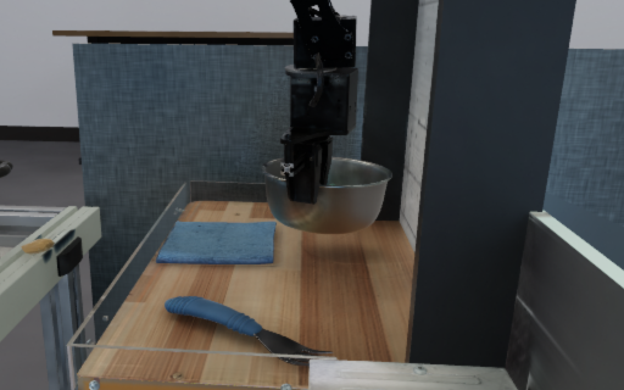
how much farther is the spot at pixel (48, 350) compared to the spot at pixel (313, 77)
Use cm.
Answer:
Estimated 26.8 cm.
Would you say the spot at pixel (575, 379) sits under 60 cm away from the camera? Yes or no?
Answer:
Yes
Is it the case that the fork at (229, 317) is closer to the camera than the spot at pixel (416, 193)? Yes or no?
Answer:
Yes
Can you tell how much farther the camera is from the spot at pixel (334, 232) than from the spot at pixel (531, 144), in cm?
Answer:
Estimated 19.4 cm.
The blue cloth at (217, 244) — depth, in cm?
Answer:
Roughly 56.0 cm.
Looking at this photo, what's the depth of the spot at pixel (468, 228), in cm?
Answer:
32.5 cm or so.
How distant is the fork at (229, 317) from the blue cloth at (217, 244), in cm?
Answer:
approx 16.5 cm
